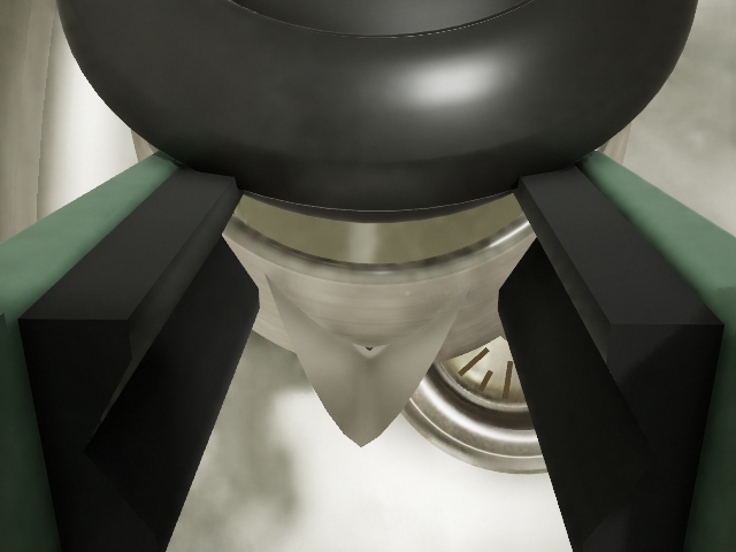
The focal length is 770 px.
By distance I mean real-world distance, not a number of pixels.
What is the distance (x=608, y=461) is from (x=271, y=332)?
0.474ft

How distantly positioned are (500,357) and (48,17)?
0.769 feet

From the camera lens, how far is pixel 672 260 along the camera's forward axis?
0.202 ft

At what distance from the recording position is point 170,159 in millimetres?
93

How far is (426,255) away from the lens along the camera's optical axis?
0.276 m

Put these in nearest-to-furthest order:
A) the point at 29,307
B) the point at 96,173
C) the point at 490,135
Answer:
1. the point at 29,307
2. the point at 490,135
3. the point at 96,173

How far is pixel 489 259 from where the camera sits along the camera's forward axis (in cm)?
13.5

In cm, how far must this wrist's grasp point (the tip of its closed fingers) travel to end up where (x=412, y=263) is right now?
2.9

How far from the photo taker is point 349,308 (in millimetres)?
147

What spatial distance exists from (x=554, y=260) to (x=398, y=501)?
27.1 centimetres

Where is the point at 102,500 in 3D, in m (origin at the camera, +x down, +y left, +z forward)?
(0.017, 0.020, 0.058)

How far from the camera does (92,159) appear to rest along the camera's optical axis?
0.313 meters

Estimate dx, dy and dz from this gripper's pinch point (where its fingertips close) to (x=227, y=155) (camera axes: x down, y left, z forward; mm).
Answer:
(-8, 17, -15)

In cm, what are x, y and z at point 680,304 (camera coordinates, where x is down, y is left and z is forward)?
(0.2, -2.2, 5.4)

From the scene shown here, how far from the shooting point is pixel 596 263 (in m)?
0.062

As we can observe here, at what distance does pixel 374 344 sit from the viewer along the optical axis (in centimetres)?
17.6

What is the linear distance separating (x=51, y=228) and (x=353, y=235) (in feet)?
0.690

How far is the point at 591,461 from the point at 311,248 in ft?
0.719

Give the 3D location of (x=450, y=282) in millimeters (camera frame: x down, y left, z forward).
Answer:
(1, -15, 136)

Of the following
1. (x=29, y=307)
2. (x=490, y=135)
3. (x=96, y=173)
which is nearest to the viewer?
(x=29, y=307)

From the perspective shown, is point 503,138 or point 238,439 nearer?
point 503,138

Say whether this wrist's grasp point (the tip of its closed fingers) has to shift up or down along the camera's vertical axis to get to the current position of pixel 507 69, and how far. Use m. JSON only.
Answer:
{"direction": "up", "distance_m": 0.017}

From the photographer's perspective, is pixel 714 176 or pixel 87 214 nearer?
pixel 87 214

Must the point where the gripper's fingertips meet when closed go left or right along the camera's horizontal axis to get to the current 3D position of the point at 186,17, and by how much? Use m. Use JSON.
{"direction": "left", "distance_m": 0.022}

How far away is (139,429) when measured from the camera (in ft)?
0.209
